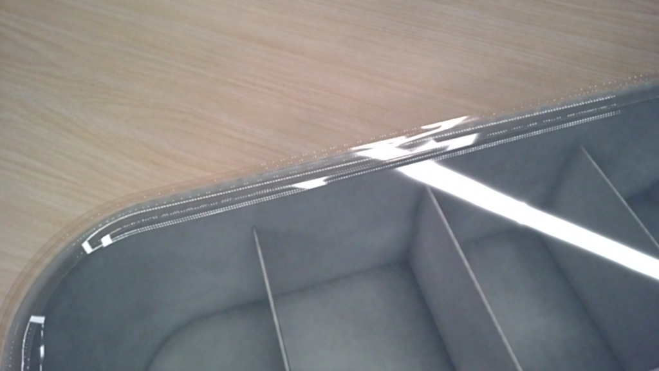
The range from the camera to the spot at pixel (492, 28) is 0.300 m.
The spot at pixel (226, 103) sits 0.264 m from the camera.
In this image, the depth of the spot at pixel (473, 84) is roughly 0.272 m.
